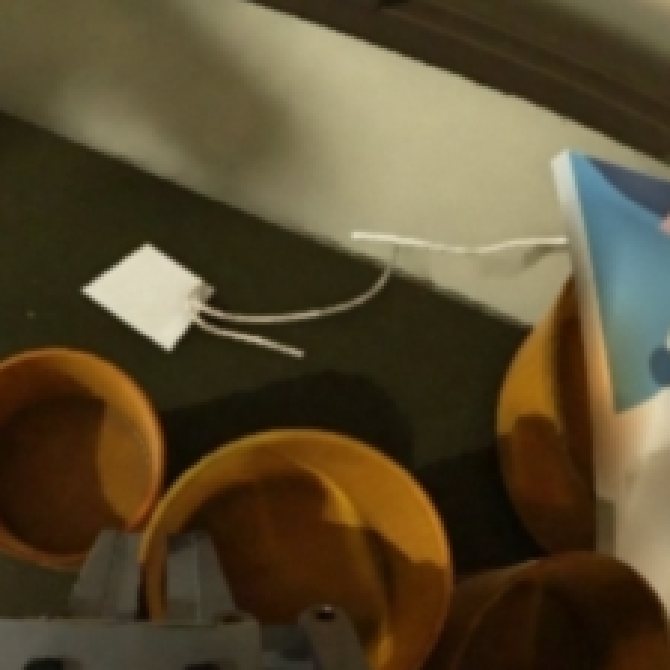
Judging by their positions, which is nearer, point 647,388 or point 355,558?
point 355,558

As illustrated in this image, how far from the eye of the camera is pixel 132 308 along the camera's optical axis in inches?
15.19

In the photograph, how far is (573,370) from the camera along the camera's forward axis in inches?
16.78

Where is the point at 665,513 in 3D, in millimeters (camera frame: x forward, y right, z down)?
(293, 163, 92)

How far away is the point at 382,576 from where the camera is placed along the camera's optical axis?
8.84 inches

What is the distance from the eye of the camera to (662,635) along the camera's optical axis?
0.664 ft

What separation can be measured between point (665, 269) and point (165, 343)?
0.920 feet

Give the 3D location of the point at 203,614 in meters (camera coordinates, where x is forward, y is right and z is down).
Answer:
(0.141, -0.026, 0.065)

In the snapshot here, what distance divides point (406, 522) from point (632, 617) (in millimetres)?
101

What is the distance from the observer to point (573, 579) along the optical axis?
0.751ft

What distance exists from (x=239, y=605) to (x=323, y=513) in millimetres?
43

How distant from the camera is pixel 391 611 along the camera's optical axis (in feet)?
0.698

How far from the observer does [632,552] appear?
28.4 cm

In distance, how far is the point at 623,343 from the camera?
0.297m

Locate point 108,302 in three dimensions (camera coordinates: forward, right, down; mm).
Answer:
(383, -136, -18)

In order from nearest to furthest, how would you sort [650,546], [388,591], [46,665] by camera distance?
[46,665], [388,591], [650,546]

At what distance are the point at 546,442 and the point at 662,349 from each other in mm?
73

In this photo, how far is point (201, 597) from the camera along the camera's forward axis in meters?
0.150

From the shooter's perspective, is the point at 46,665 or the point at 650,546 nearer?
the point at 46,665

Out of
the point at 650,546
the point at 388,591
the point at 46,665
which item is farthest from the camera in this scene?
the point at 650,546

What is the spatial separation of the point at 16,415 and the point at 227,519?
4.77 inches

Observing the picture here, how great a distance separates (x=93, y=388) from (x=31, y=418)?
3.5cm
